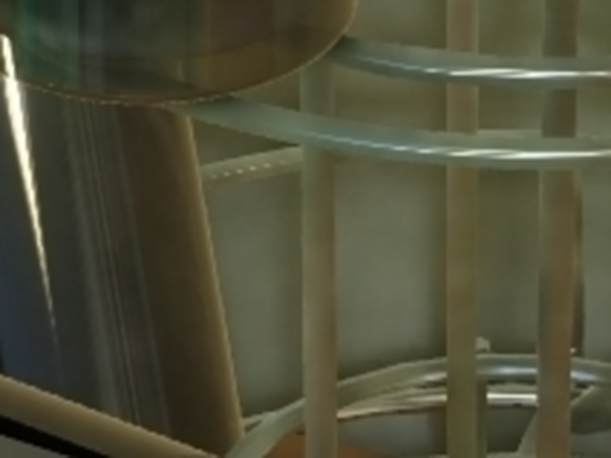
How far back from the lens is the point at (x=402, y=90)? 68.5 cm
Looking at this photo, what's the depth of the point at (x=217, y=252)? 71.3 cm
camera to the point at (x=312, y=430) distance pls 56.4 cm
